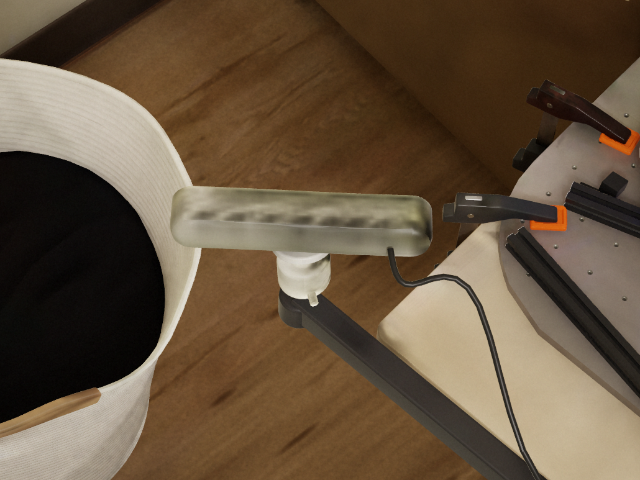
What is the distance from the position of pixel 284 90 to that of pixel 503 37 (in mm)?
499

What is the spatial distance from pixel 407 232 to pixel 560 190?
0.600 metres

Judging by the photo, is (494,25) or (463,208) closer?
(463,208)

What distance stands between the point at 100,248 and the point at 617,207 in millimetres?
538

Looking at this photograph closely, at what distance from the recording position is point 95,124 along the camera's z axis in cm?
206.0

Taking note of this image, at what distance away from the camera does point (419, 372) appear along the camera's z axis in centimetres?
185.9

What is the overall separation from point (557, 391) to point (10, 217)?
615 millimetres

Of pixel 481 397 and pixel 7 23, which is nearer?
pixel 481 397

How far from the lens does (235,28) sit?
3.017 meters

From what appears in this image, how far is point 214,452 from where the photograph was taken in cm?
268.1

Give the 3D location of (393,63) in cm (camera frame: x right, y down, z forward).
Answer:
(10.2, -24.5, 285.3)

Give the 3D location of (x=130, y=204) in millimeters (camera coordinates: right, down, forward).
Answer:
(-194, -36, 2103)

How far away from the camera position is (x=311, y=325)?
1.460 meters

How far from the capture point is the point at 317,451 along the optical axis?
105.74 inches

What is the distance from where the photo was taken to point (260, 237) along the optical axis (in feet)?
4.491

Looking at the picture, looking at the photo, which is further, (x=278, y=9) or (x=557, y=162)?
(x=278, y=9)

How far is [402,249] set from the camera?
137.4cm
